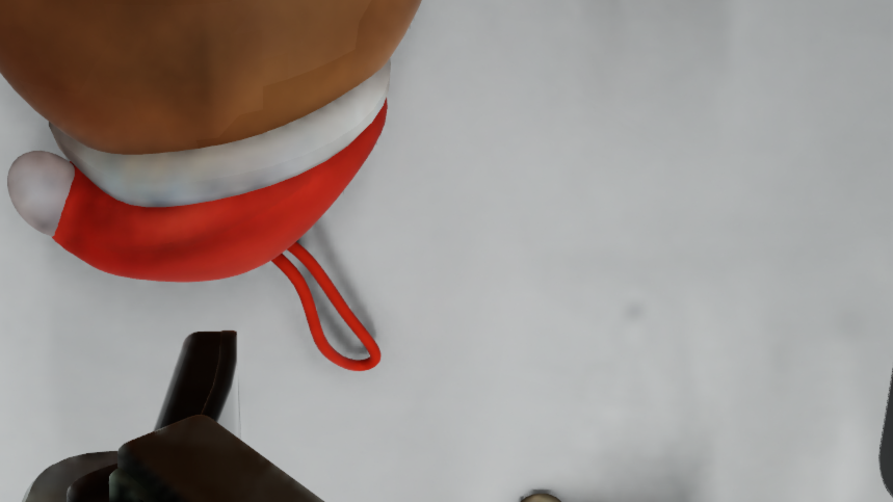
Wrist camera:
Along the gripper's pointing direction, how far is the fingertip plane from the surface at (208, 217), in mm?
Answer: About 67 mm, forward only.
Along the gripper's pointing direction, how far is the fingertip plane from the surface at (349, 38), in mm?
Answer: About 63 mm, forward only.
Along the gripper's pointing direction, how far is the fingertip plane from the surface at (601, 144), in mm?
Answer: About 130 mm, forward only.
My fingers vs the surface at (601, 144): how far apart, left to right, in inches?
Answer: Around 1.2 in to the right.
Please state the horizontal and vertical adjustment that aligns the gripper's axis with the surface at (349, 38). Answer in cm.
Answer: It's 2.9 cm to the left and 3.2 cm up.
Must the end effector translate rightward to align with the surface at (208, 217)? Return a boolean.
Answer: false
